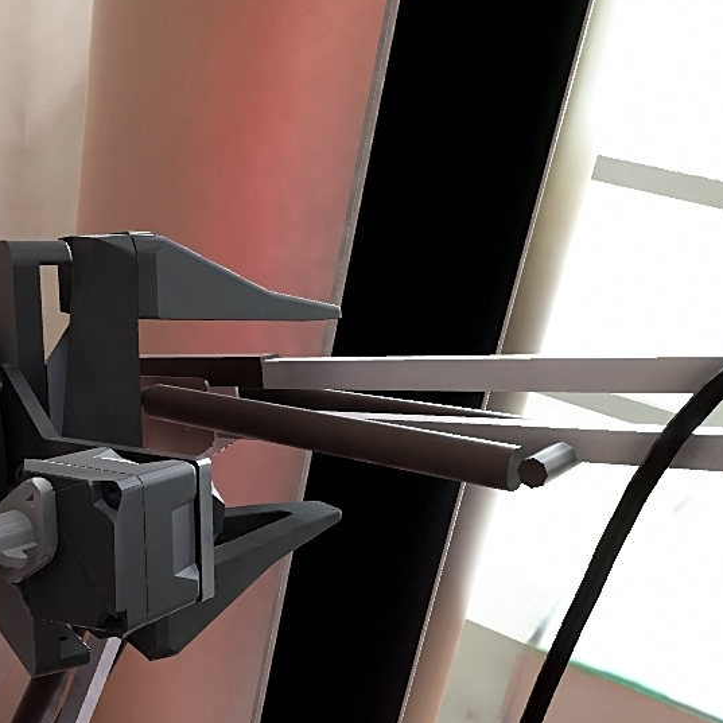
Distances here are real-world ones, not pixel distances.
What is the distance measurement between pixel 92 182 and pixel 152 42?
109 mm

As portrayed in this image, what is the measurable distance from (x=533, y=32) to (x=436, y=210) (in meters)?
0.105

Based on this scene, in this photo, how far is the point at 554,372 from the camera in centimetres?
24.1

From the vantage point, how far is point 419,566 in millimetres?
620

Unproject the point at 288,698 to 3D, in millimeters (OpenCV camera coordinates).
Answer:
(-50, 233, 618)

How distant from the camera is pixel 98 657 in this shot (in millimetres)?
349

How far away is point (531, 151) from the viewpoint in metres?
0.537

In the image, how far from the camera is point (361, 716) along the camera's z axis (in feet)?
2.127

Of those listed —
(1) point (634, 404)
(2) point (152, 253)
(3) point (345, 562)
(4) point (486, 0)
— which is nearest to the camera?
(2) point (152, 253)

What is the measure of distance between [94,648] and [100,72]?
0.373 m

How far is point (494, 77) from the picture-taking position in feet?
1.656

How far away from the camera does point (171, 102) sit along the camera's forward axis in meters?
0.523

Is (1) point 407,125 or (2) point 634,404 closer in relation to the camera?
(1) point 407,125

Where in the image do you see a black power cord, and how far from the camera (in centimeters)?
(591, 578), 22.6 centimeters

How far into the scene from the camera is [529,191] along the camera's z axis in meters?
0.549

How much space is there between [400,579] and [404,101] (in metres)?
0.310

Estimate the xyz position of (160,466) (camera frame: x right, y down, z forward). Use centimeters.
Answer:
(-3.3, 1.7, 14.7)

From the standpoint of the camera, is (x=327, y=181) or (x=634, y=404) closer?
(x=327, y=181)
